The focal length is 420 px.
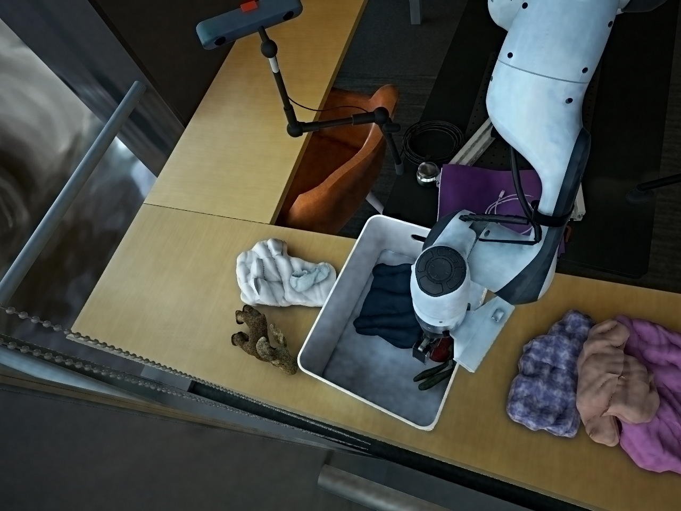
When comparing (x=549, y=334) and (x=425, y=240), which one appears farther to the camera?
(x=549, y=334)

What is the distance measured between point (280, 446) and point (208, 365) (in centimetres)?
57.7

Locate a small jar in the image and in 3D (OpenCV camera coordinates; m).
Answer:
(427, 179), at (0.228, -0.198, 1.091)

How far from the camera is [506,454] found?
2.669 ft

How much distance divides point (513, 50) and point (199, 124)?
122.6 centimetres

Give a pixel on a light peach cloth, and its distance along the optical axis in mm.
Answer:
[622, 386], 749 mm

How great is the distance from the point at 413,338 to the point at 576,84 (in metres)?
0.578

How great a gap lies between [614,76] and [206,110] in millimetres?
1281

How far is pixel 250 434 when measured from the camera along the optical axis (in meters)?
0.439

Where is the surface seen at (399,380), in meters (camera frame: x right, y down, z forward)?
(0.129, 0.274, 0.918)

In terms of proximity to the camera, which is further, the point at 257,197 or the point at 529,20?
the point at 257,197

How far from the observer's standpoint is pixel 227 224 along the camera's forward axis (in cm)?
123.0

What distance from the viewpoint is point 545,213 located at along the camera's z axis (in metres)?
0.540

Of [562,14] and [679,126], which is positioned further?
[679,126]

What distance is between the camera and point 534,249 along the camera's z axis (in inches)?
22.29

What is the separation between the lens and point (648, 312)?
872 mm

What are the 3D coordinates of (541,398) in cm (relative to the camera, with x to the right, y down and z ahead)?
(39.3, 27.9, 81.5)

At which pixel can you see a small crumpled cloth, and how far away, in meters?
(300, 278), 1.011 meters

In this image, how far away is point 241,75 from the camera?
5.037ft

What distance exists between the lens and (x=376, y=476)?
4.252ft

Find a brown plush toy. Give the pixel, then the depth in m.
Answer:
(257, 330), 0.969 m
